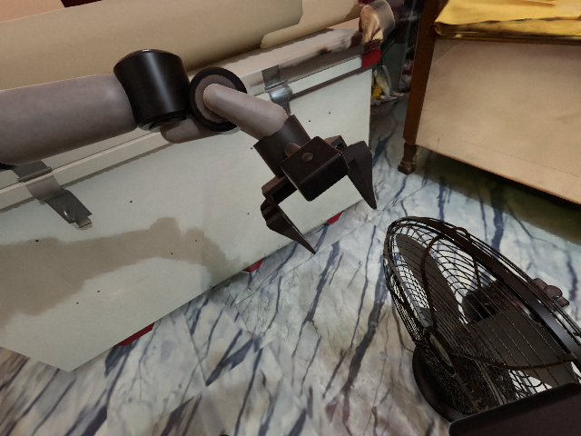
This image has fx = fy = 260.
### I need the actual distance from point column 477, row 3 to the black wire fan cage at column 452, row 362, not the on-screen one.
approx. 100.7 cm

### I need the actual distance from point column 70, row 52 to point column 229, row 96, not the on-screen one.
approx. 55.6 cm

### I need the actual distance from point column 16, row 54 to point column 392, row 52, not the on-screen one.
approx. 178.8 cm

### I need the actual distance from point column 349, row 146 to point column 118, row 77, not the on-screen one.
approx. 22.8 cm

### Give me the range from the camera to the black wire fan cage at column 452, row 362.
approx. 41.0 cm

